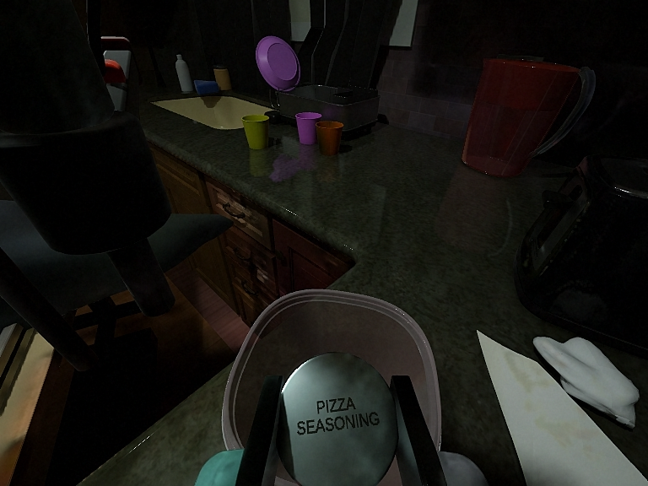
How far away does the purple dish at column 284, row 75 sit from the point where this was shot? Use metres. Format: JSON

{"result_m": 1.020}

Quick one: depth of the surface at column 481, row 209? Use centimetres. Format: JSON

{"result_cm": 60.3}

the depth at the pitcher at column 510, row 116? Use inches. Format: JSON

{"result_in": 25.7}

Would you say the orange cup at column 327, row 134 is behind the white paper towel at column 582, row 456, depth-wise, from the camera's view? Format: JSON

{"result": true}

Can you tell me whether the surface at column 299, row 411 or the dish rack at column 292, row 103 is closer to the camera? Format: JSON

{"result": "surface at column 299, row 411"}

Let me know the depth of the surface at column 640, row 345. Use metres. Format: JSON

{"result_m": 0.323}

